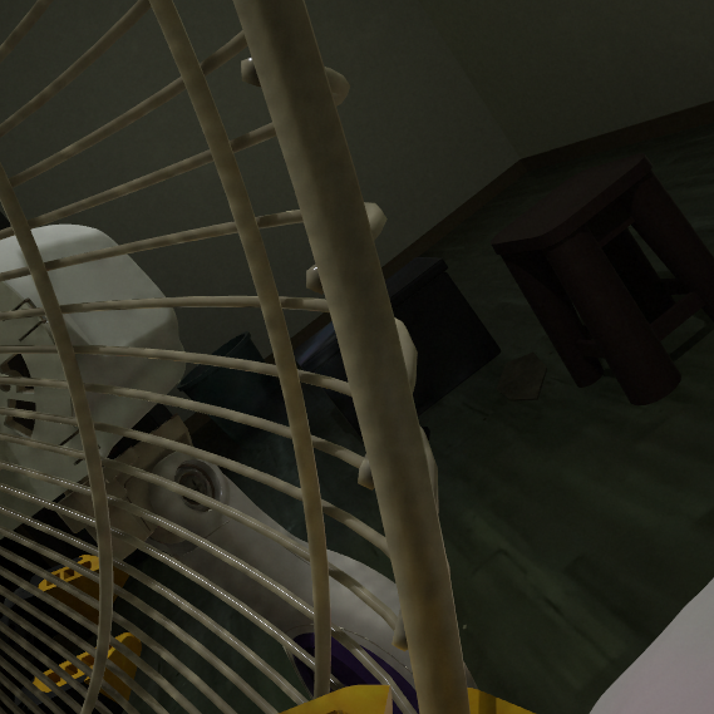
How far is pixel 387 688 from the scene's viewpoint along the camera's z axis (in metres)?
0.09

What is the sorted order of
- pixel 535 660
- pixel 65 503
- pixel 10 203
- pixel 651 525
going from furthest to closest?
pixel 651 525
pixel 535 660
pixel 65 503
pixel 10 203

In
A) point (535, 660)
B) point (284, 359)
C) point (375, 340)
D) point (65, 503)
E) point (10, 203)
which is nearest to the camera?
point (375, 340)

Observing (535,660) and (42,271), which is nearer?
(42,271)

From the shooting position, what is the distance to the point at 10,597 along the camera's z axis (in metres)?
0.16

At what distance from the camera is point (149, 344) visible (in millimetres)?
400

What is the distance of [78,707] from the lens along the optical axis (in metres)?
0.17

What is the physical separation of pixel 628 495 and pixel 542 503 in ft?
0.70

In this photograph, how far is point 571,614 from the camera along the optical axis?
4.347 ft

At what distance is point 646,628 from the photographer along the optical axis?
1193 millimetres

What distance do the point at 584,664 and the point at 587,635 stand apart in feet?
0.19

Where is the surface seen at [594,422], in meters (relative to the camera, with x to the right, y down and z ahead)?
(0.557, 0.153, 1.815)

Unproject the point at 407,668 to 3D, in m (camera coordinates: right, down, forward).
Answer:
(0.027, 0.166, 0.413)

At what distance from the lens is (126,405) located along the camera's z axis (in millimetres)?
367

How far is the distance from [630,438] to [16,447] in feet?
4.99

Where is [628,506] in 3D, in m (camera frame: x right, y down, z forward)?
(0.516, 0.284, 1.472)

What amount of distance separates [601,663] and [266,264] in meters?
1.26

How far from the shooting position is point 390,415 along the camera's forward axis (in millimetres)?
39

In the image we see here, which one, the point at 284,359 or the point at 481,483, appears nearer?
the point at 284,359

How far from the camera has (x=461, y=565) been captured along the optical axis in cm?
166.8

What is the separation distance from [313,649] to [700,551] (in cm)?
103.1

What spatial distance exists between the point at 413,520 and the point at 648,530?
4.809ft

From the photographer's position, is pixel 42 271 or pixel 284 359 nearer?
pixel 284 359
